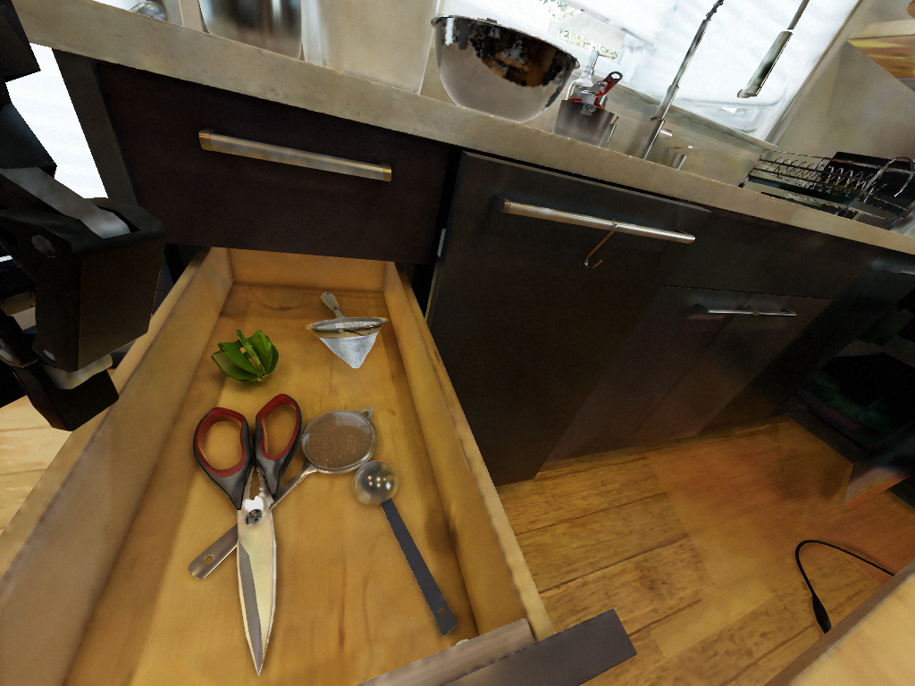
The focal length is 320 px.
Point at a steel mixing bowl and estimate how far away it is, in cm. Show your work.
Pixel: (474, 74)
Edges: (435, 52), (562, 89)
Size in the image = sqrt((562 - 435)^2 + (89 - 52)^2) = 132 px
Physical size: about 16.6 cm
Distance = focal length * physical size / size in the image = 320 * 16.6 / 132 = 40.2 cm
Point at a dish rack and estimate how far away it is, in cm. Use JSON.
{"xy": [896, 196], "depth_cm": 105.5}
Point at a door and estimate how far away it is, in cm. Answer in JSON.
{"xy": [744, 335], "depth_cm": 89.1}
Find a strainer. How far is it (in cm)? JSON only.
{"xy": [346, 445], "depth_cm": 31.5}
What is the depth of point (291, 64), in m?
0.287
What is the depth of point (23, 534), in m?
0.160
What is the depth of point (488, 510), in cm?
22.5
